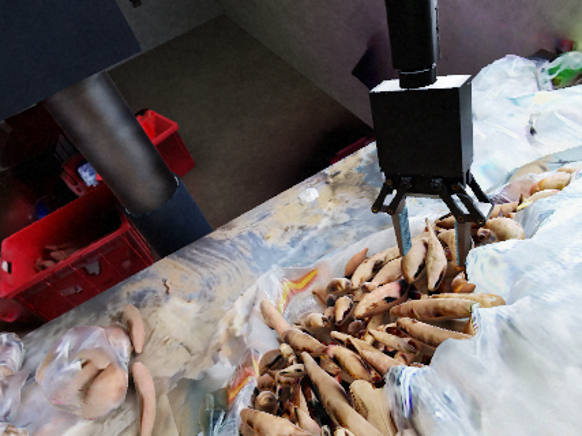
Operator: Which lies at a shorter distance from the camera: point (240, 199) or the sweet potato seen at (435, 271)? Use a full sentence.
Robot: Point (240, 199) and the sweet potato seen at (435, 271) differ in depth, and the closer of them is the sweet potato seen at (435, 271).
Operator: Point (489, 423) is how far from the camera? Use a full sentence.
Robot: From the lens, point (489, 423) is about 393mm away.
Operator: distance camera point (72, 277)
Use a full sentence.
Robot: The distance between the lens and point (72, 277) is 2011mm.
Operator: Next, the distance between the sweet potato seen at (435, 271) and point (240, 199). Use a full sentence.
Robot: Measured in 3D, the distance from the sweet potato seen at (435, 271) to point (240, 199) is 1848mm.
